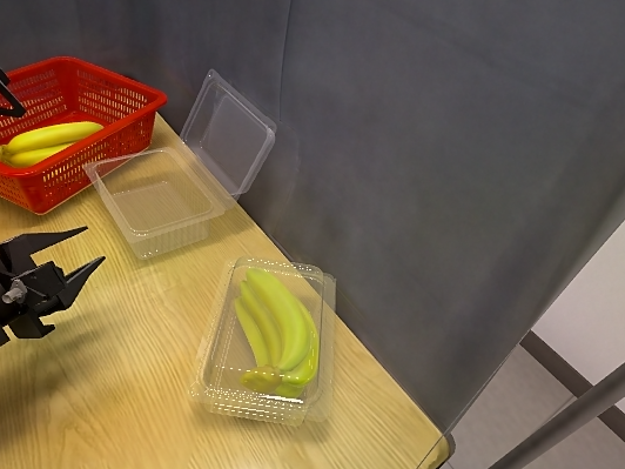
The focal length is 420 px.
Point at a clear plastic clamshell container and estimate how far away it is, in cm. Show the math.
Pixel: (261, 320)
Opposite edges: (255, 419), (280, 261)
Apparent size = √((280 − 255)² + (419 − 261)²) = 160 px
Actual size ≈ 19.2 cm
Depth = focal length × actual size / apparent size = 420 × 19.2 / 160 = 50.4 cm
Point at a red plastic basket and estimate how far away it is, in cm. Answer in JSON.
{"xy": [27, 181], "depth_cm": 61.4}
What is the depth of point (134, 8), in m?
0.91
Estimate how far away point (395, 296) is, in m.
0.56
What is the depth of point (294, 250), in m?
0.72
